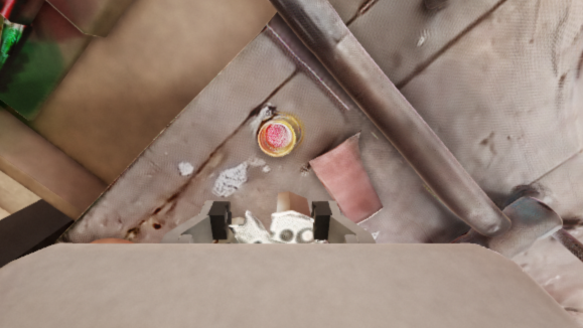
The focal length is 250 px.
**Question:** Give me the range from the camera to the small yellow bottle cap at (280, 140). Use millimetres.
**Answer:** Its depth is about 223 mm.

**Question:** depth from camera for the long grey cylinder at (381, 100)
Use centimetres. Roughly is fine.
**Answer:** I'd estimate 19 cm.

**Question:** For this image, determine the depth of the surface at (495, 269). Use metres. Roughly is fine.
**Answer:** The camera is 0.10 m from the surface at (495, 269).

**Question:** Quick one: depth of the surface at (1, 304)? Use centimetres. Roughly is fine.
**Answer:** I'd say 7 cm.

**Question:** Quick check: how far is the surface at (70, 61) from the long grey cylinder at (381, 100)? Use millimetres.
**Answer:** About 349 mm apart.

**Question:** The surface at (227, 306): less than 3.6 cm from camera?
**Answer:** no

